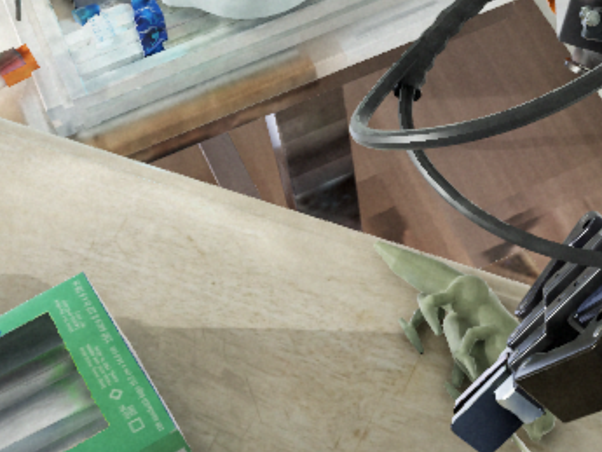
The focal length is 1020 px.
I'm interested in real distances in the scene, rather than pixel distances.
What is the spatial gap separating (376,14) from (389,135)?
76.7cm

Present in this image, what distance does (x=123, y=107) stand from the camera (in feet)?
3.150

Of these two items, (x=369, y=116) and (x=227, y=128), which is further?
(x=227, y=128)

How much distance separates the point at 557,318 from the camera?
38.6 centimetres

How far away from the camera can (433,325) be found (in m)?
0.615

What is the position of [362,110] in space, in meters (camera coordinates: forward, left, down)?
(0.294, -0.018, -0.033)

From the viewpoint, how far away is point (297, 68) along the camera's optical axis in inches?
38.22

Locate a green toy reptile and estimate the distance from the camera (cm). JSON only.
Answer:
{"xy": [491, 327], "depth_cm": 61.1}

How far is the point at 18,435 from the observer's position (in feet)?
1.920

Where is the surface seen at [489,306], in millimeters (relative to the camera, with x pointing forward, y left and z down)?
(623, -117, 50)

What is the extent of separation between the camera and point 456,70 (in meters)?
1.985

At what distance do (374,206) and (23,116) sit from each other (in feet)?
3.087

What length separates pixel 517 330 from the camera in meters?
0.419

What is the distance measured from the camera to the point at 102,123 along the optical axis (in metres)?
0.964

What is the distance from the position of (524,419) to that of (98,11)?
70.7 cm

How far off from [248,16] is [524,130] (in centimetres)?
104.6

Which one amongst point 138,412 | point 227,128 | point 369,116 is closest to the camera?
point 369,116
